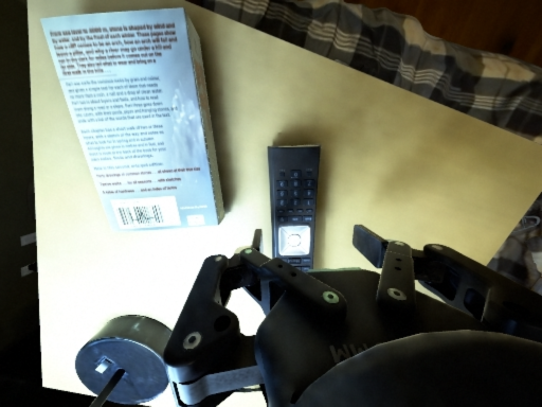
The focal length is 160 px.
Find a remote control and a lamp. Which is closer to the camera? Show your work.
Remote control: at (288, 244), depth ≈ 17.2 cm
Lamp: at (106, 372), depth ≈ 20.8 cm
Depths: 17.2 < 20.8
Closer to the camera: remote control
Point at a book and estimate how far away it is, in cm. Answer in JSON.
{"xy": [140, 126], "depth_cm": 13.6}
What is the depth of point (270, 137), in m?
0.168
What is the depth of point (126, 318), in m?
0.218
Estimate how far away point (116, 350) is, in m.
0.199
